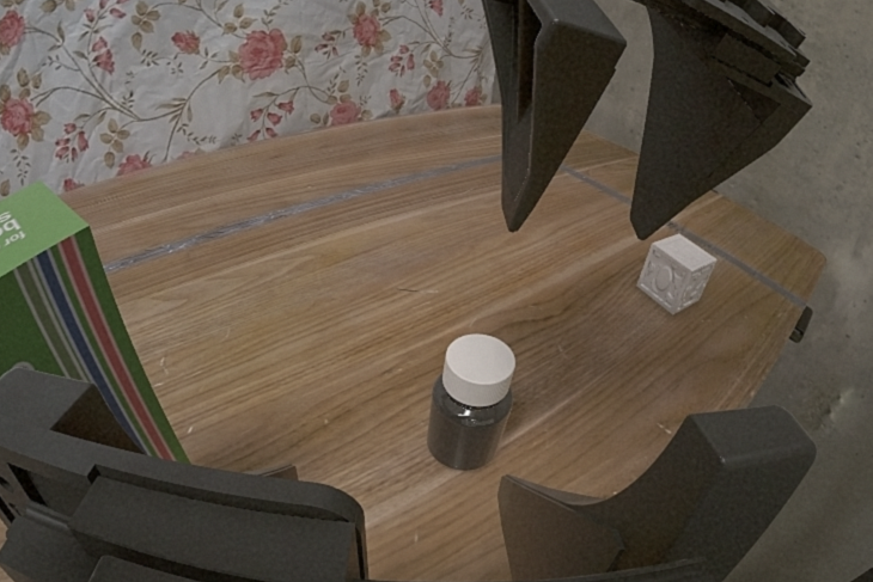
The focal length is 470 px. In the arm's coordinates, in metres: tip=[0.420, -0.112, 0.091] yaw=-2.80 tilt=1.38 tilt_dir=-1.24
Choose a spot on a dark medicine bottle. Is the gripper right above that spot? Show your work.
Dark medicine bottle: pixel (470, 436)
Where the gripper would land: (393, 571)
Offset right in the picture: about 0.038 m
Offset up in the picture: about 0.066 m
Picture right, in the arm's axes = (cos(yaw), sin(yaw)) = (cos(-2.80), sin(-2.80)) = (-0.942, -0.335)
Picture up, in the arm's axes = (-sin(yaw), cos(yaw)) = (0.335, -0.942)
Move = offset right * picture right + offset up * picture up = 0.038 * (-0.942, -0.335) + 0.066 * (0.335, -0.942) = (-0.014, -0.075) m
Target = tip + move = (0.420, -0.112) + (-0.014, -0.075) = (0.406, -0.187) m
Distance to move = sqrt((-0.014)^2 + (-0.075)^2) = 0.076 m
Lined up (within 0.02 m)? 0.076 >= 0.02, so no
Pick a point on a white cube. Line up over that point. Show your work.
White cube: pixel (678, 262)
Where the gripper would land: (393, 571)
Offset right in the picture: about 0.246 m
Offset up in the picture: about 0.244 m
Picture right, in the arm's axes = (cos(yaw), sin(yaw)) = (cos(-2.80), sin(-2.80)) = (-0.942, -0.335)
Picture up, in the arm's axes = (-sin(yaw), cos(yaw)) = (0.335, -0.942)
Move = offset right * picture right + offset up * picture up = 0.246 * (-0.942, -0.335) + 0.244 * (0.335, -0.942) = (-0.150, -0.312) m
Target = tip + move = (0.420, -0.112) + (-0.150, -0.312) = (0.270, -0.424) m
Distance to move = sqrt((-0.150)^2 + (-0.312)^2) = 0.346 m
Already lined up (within 0.02 m)? 0.346 >= 0.02, so no
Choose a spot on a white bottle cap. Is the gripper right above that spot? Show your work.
White bottle cap: pixel (468, 359)
Where the gripper would land: (393, 571)
Offset right in the picture: about 0.033 m
Offset up in the picture: about 0.087 m
Picture right, in the arm's axes = (cos(yaw), sin(yaw)) = (cos(-2.80), sin(-2.80)) = (-0.942, -0.335)
Picture up, in the arm's axes = (-sin(yaw), cos(yaw)) = (0.335, -0.942)
Move = offset right * picture right + offset up * picture up = 0.033 * (-0.942, -0.335) + 0.087 * (0.335, -0.942) = (-0.002, -0.093) m
Target = tip + move = (0.420, -0.112) + (-0.002, -0.093) = (0.418, -0.205) m
Distance to move = sqrt((-0.002)^2 + (-0.093)^2) = 0.093 m
Lined up (within 0.02 m)? 0.093 >= 0.02, so no
